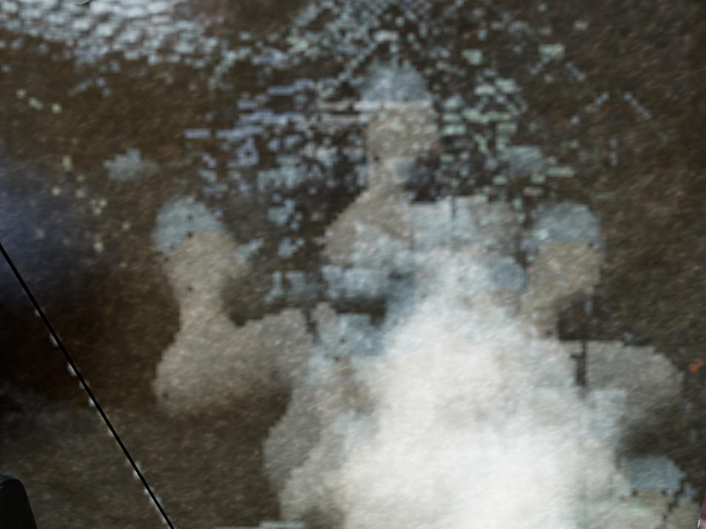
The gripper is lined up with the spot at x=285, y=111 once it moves twenty-four millimetres left and thirty-nine millimetres up.
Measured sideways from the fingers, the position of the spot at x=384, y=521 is three millimetres right.
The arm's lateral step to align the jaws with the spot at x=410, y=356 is eleven millimetres right.
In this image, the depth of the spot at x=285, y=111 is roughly one hundred sixty-four millimetres.
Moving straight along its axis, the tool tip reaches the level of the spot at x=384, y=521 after one hundred two millimetres.
